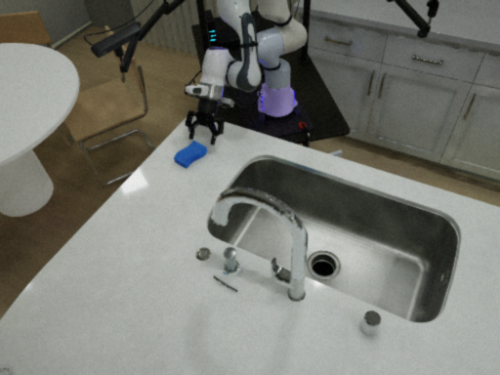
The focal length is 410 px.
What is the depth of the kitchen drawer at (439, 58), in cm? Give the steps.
Actual span ≈ 46.9 cm
Opposite edges: (385, 47), (478, 67)
Span in pixels = sqrt((478 - 385)^2 + (67 - 47)^2) = 95 px
Distance = focal length * actual span / span in pixels = 410 * 46.9 / 95 = 202.4 cm
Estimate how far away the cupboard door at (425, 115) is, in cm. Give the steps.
Actual span ≈ 47.5 cm
Opposite edges: (373, 104), (455, 122)
Span in pixels = sqrt((455 - 373)^2 + (122 - 104)^2) = 84 px
Distance = focal length * actual span / span in pixels = 410 * 47.5 / 84 = 231.8 cm
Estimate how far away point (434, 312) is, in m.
1.179
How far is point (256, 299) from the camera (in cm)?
114.8
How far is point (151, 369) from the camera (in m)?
1.037
